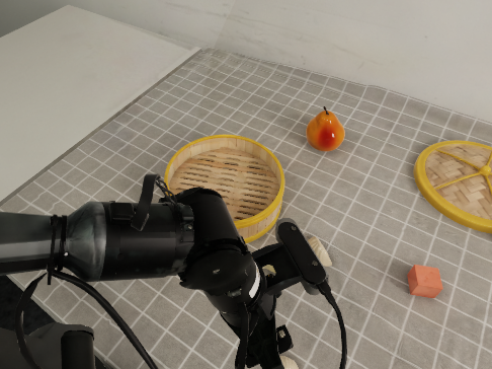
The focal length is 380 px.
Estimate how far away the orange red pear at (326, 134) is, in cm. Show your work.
Physical span ≈ 8.0 cm
Edge pixels: (311, 119), (339, 146)
Span in pixels = √((339 - 311)² + (146 - 119)²) = 39 px
Distance from the camera = focal length · physical span / span in pixels = 380 · 8.0 / 39 = 77.9 cm
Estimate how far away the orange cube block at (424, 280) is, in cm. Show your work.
Physical span ≈ 4.7 cm
Edge pixels: (422, 296), (427, 266)
Span in pixels = √((427 - 422)² + (296 - 266)²) = 30 px
Distance from the camera = focal length · physical span / span in pixels = 380 · 4.7 / 30 = 59.5 cm
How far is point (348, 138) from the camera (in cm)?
84.9
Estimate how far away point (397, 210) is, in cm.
70.9
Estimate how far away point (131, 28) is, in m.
1.256
